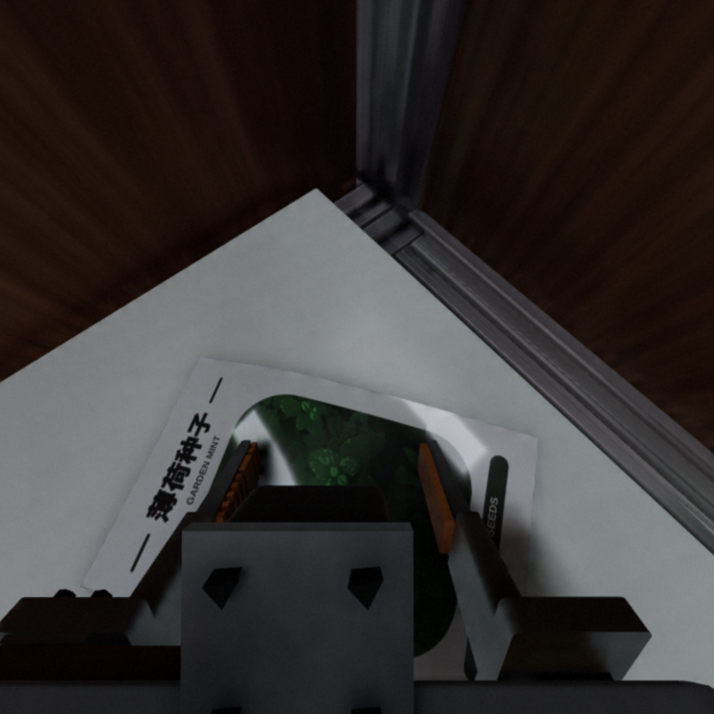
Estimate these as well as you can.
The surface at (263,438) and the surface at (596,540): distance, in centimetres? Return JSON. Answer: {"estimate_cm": 15}
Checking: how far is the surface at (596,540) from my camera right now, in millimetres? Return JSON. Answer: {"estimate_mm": 130}
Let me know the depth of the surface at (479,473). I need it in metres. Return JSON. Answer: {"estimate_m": 0.14}
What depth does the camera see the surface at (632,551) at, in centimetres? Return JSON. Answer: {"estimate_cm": 13}
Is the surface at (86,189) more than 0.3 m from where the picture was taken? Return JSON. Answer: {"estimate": false}
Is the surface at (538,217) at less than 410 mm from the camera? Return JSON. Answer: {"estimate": true}
